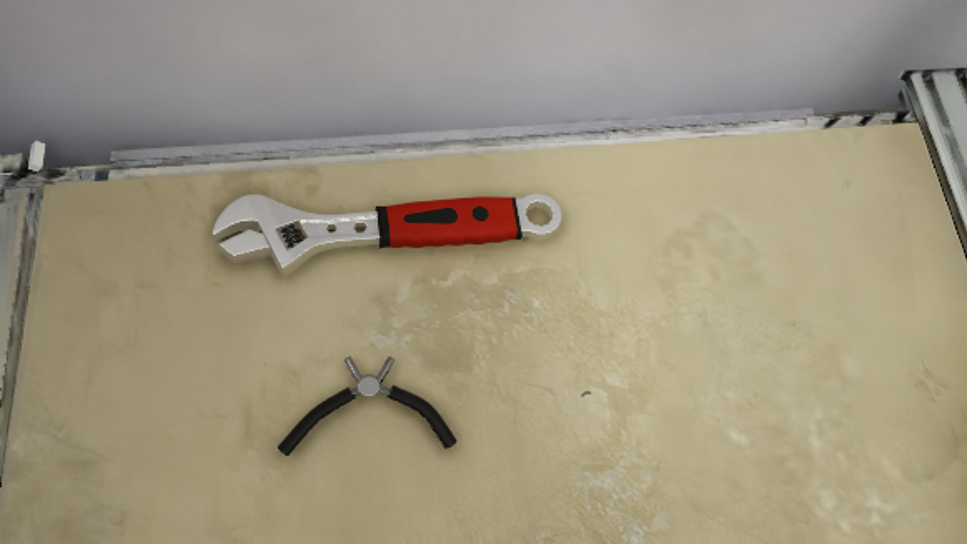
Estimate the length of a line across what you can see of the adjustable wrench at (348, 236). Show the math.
Actual size: about 25.0 cm
Edges: (213, 237), (552, 235)
Size in the image = sqrt((552 - 213)^2 + (237 - 235)^2) = 339 px
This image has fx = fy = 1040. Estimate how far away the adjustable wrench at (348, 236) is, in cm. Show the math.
Depth = focal length * actual size / size in the image = 1040 * 25.0 / 339 = 76.7 cm
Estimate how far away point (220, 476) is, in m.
0.684
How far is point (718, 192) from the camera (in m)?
0.813
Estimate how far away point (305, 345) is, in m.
0.732
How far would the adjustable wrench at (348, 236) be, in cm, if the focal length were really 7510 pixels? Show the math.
Depth = focal length * actual size / size in the image = 7510 * 25.0 / 339 = 553.8 cm
